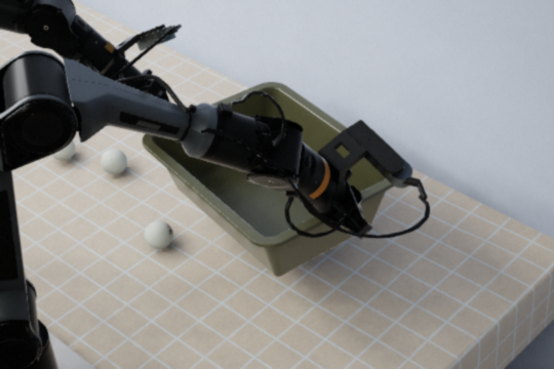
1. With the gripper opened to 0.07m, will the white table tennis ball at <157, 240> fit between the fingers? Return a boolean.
true
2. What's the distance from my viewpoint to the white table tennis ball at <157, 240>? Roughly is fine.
1.4m
